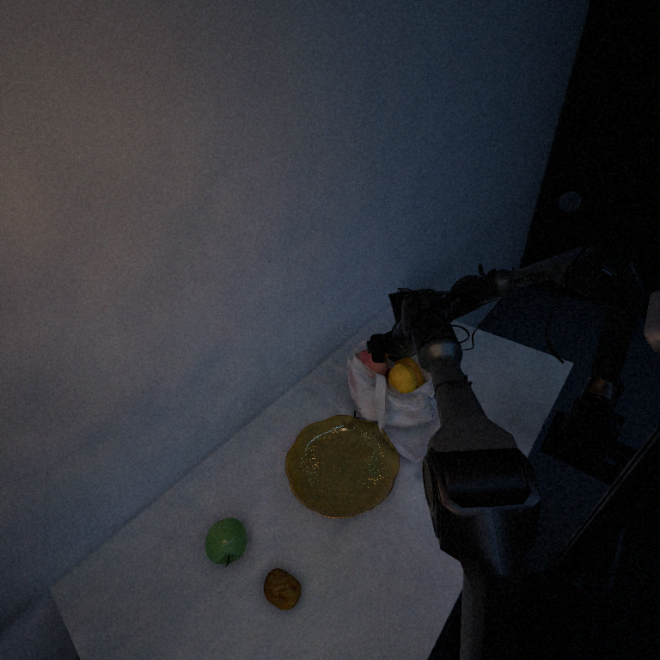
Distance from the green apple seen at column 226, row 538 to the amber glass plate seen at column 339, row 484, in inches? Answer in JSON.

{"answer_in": 10.0}

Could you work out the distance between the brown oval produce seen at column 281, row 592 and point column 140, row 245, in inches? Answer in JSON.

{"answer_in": 24.3}

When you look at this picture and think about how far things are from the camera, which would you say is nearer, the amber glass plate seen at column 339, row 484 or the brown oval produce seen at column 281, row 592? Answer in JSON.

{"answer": "brown oval produce"}

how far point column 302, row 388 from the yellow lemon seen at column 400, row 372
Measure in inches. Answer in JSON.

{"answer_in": 12.3}

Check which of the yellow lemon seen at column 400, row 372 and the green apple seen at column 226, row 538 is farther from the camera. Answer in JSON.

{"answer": "yellow lemon"}

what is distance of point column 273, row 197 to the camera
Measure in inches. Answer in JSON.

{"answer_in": 30.4}

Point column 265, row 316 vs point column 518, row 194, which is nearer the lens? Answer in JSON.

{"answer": "point column 265, row 316"}

